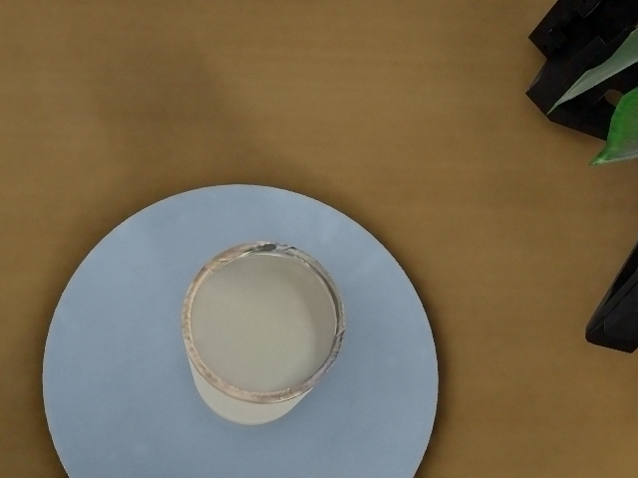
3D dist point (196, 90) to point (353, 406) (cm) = 16
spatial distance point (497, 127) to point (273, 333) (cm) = 18
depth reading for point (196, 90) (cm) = 49
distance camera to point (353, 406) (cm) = 45
